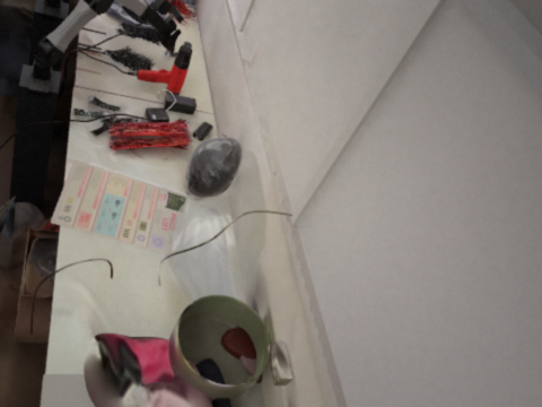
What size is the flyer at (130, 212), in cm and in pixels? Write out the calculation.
Physical size ≈ 37.2 cm
Opposite edges: (62, 191), (171, 225)
Size in the image = √((171 − 62)² + (225 − 191)²) = 114 px
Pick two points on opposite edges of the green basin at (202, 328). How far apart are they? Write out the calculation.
Physical size ≈ 28.1 cm
Opposite edges: (179, 316), (260, 375)
Size in the image = √((260 − 179)² + (375 − 316)²) = 100 px
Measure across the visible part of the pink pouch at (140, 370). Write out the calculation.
Physical size ≈ 23.0 cm
Opposite edges: (83, 370), (172, 370)
Size in the image = 172 − 83 = 89 px
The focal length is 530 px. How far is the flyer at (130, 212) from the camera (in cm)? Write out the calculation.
Distance from the camera = focal length × physical size ÷ size in the image = 530 × 37.2 ÷ 114 = 172.9 cm
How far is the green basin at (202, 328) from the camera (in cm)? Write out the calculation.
Distance from the camera = focal length × physical size ÷ size in the image = 530 × 28.1 ÷ 100 = 148.9 cm
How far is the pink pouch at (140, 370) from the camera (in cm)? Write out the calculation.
Distance from the camera = focal length × physical size ÷ size in the image = 530 × 23.0 ÷ 89 = 137.0 cm
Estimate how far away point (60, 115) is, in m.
3.034
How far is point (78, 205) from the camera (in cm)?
171.3
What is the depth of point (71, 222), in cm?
166.0
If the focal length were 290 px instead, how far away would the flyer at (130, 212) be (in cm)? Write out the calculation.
Distance from the camera = focal length × physical size ÷ size in the image = 290 × 37.2 ÷ 114 = 94.6 cm
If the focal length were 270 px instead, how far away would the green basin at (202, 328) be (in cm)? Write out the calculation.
Distance from the camera = focal length × physical size ÷ size in the image = 270 × 28.1 ÷ 100 = 75.9 cm
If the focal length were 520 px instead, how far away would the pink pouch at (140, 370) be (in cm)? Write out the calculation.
Distance from the camera = focal length × physical size ÷ size in the image = 520 × 23.0 ÷ 89 = 134.4 cm
